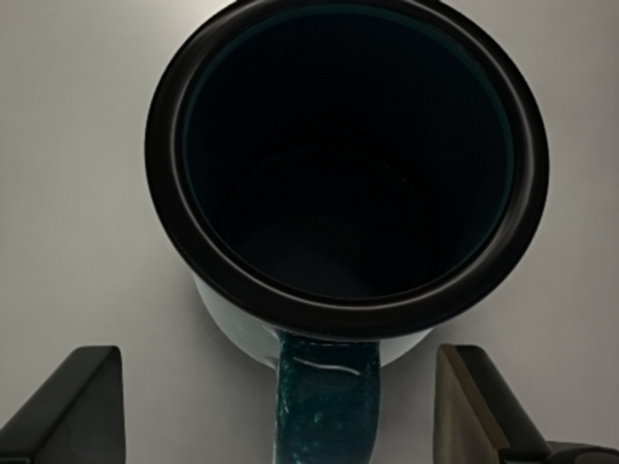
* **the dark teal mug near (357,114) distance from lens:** 24.0 centimetres.
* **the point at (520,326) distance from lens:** 25.5 centimetres.
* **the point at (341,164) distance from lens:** 25.9 centimetres.
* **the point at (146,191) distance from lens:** 26.5 centimetres.
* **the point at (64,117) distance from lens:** 27.4 centimetres.
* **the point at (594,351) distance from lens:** 25.3 centimetres.
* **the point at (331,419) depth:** 16.1 centimetres.
